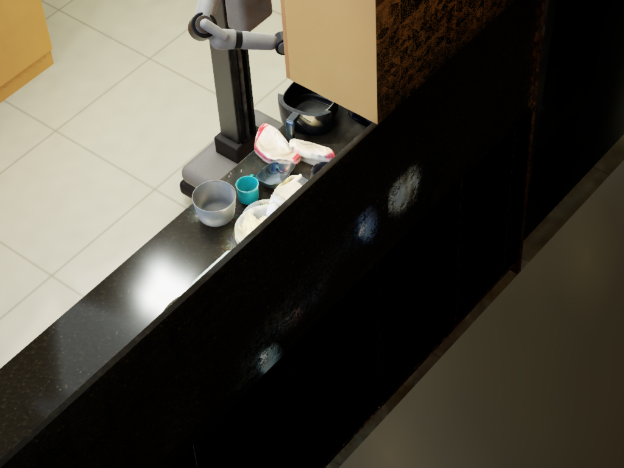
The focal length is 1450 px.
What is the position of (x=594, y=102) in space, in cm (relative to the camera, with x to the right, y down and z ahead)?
(110.0, -51.4, 564.4)

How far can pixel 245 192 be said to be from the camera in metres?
4.70

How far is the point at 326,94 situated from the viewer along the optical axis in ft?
13.90

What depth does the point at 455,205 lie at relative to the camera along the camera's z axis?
192.13 inches

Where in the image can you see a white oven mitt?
[265,137]

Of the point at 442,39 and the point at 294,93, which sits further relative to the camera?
the point at 294,93

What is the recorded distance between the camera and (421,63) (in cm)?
433.5

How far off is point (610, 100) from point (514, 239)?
2.541ft

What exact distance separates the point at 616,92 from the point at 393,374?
156.8cm

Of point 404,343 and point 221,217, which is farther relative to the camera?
point 404,343

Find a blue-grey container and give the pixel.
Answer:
(275, 171)

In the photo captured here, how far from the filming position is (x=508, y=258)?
5517 millimetres

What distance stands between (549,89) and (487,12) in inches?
33.69

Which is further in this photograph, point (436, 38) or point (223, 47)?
point (223, 47)

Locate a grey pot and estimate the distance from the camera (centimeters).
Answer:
(216, 203), 475.5 centimeters

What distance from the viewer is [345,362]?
4748 millimetres

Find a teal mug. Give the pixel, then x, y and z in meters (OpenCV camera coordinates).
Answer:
[249, 190], at (-0.206, -0.144, 4.790)

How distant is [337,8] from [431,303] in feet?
4.85

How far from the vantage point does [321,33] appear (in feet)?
13.36

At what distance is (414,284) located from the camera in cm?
491.0

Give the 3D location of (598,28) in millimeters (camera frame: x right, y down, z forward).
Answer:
(1046, -748, 5285)
